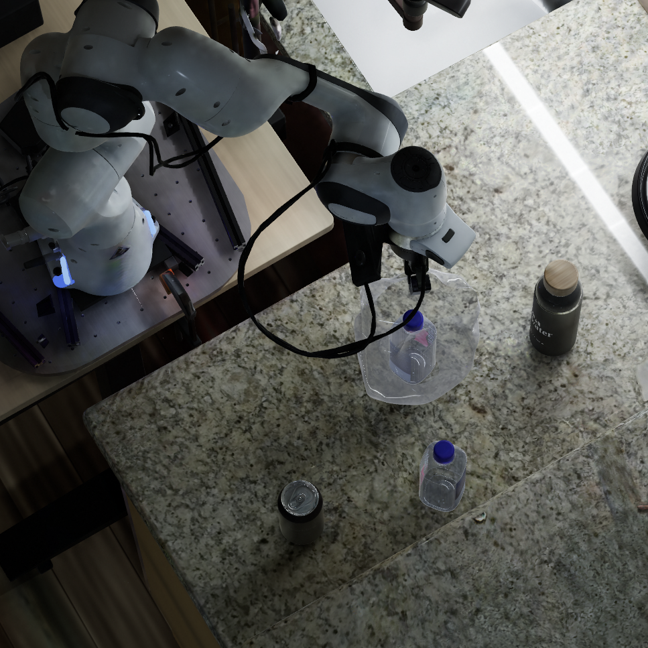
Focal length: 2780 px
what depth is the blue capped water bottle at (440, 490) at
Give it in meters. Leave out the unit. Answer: 4.04
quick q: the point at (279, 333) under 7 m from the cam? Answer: yes
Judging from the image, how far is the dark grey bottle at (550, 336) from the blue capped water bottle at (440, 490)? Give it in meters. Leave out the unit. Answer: 0.30
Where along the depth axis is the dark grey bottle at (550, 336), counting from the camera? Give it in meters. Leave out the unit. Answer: 4.14
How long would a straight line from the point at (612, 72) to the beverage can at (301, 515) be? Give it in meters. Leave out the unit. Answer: 0.93
